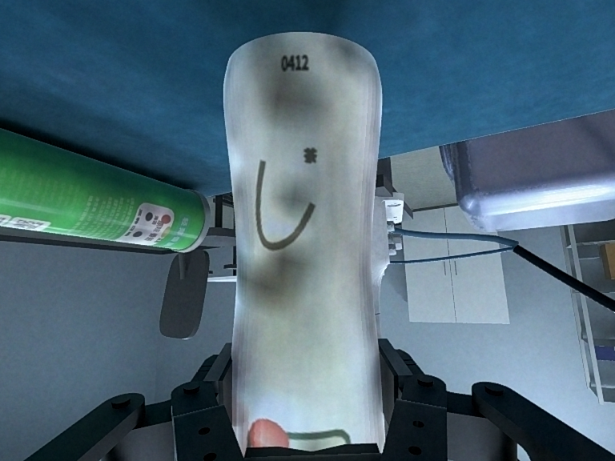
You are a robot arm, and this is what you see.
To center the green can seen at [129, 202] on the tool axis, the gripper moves 147 mm left and 76 mm up.
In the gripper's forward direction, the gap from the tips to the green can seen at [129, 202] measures 139 mm.
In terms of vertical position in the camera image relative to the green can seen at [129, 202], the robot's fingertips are further down.
